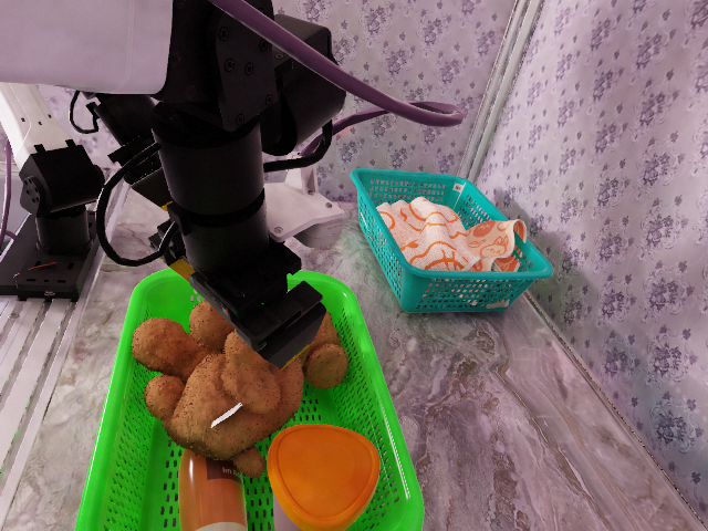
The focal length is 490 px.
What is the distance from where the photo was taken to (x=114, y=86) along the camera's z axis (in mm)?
183

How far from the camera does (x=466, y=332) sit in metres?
0.773

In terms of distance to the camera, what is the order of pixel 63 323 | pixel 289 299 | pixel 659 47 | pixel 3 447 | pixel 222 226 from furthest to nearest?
1. pixel 659 47
2. pixel 63 323
3. pixel 3 447
4. pixel 289 299
5. pixel 222 226

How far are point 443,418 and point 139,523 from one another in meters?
0.354

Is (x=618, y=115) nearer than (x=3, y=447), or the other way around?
(x=3, y=447)

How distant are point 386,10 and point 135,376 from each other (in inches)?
30.38

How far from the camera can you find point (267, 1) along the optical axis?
22.6 centimetres

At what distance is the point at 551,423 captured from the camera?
649 millimetres

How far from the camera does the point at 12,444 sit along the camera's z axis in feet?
1.619

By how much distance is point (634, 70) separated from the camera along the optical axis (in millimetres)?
724

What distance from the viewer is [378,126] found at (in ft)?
3.408

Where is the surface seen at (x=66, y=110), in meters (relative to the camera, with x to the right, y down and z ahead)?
(-0.525, -0.284, 0.902)

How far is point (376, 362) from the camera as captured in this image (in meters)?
0.535

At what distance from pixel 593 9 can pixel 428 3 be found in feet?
0.935

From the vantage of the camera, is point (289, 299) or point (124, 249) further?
point (124, 249)

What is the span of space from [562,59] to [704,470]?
680 millimetres

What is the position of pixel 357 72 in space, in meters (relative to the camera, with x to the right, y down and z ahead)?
(0.008, -0.378, 0.966)
